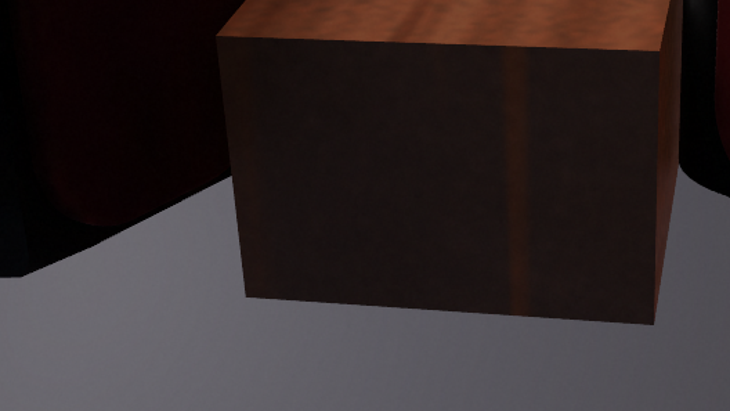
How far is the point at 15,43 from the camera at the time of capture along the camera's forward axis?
124 millimetres

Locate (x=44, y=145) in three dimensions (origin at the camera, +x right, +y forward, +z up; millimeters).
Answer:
(-28, 127, 5)

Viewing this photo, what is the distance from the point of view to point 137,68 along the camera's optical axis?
13.4 cm

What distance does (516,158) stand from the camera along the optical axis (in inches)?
5.29

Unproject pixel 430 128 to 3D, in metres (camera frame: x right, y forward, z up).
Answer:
(0.006, 0.135, 0.007)

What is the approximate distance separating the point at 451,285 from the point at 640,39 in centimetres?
3.1

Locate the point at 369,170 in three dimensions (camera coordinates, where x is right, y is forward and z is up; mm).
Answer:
(0, 139, 3)

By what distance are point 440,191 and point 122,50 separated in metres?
0.03

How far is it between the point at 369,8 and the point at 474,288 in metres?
0.03

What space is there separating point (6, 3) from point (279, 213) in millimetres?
35

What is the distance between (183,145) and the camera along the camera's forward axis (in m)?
0.14

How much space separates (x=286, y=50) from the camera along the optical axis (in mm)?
136

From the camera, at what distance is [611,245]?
0.444ft

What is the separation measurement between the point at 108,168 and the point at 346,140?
0.073 ft

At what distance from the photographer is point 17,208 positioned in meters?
0.13

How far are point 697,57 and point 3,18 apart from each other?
0.07 metres

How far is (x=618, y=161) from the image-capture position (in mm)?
132

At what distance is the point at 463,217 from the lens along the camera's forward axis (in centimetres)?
13.8
